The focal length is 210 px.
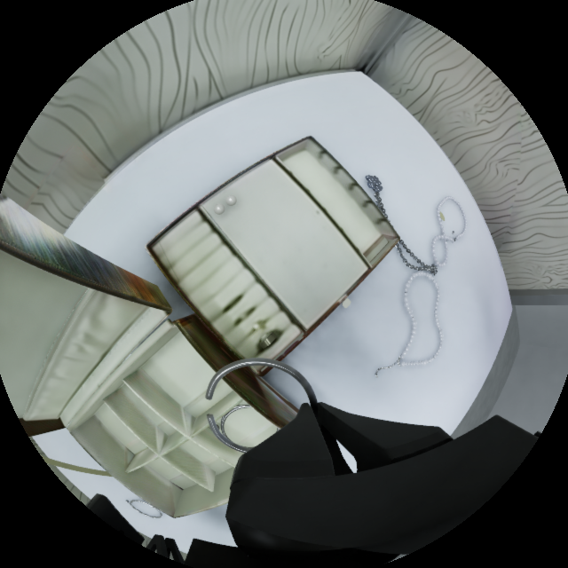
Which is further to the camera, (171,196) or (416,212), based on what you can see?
(416,212)

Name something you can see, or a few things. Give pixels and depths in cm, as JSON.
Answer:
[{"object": "brown jewelry tray", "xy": [298, 216], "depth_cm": 18.7}, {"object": "open cuff bracelet", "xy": [208, 396], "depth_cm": 9.1}, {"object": "silver chain necklace", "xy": [433, 267], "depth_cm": 24.1}, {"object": "pearl necklace", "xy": [406, 286], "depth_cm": 23.0}]

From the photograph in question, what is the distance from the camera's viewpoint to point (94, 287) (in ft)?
0.201

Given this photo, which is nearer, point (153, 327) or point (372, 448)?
point (372, 448)

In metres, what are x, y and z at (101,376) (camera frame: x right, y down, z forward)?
(-0.157, 0.080, 0.114)

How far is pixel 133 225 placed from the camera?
181mm

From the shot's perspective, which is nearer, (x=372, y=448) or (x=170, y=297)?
(x=372, y=448)

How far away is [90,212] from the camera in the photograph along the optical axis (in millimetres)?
168

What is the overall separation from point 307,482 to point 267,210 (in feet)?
0.624

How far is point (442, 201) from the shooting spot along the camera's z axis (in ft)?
0.841

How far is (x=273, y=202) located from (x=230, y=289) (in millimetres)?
90

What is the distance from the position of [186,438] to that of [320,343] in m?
0.174

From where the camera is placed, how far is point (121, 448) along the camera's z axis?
146mm

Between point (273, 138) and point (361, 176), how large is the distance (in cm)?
12.5

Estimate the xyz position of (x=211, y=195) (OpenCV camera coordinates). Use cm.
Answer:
(-7.0, -8.5, 17.8)

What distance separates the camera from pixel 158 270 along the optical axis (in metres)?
0.186

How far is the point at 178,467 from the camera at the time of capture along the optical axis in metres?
0.140

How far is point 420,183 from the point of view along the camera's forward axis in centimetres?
25.5
